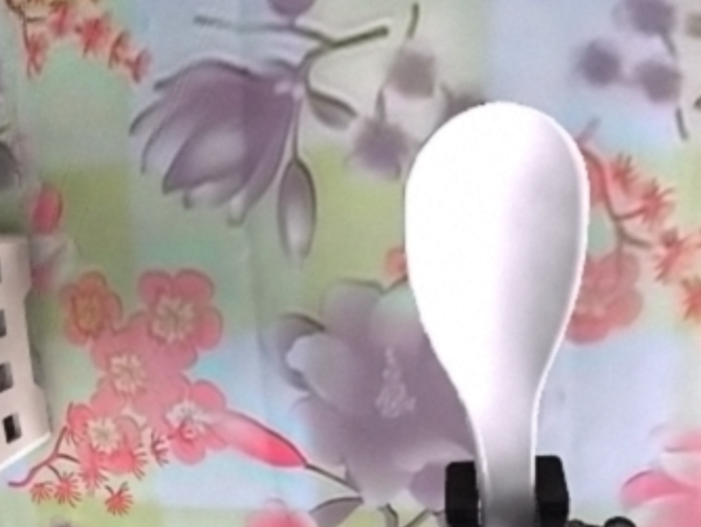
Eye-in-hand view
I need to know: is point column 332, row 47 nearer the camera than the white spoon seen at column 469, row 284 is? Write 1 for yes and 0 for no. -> 0
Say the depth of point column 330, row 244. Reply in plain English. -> Estimated at 8.2 in.
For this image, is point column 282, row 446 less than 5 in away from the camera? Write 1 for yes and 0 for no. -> 0
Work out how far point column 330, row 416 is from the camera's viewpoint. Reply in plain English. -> Somewhere near 8.4 in.
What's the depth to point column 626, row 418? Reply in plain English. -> Its depth is about 7.8 in.
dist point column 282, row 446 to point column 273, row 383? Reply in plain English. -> About 0.8 in.
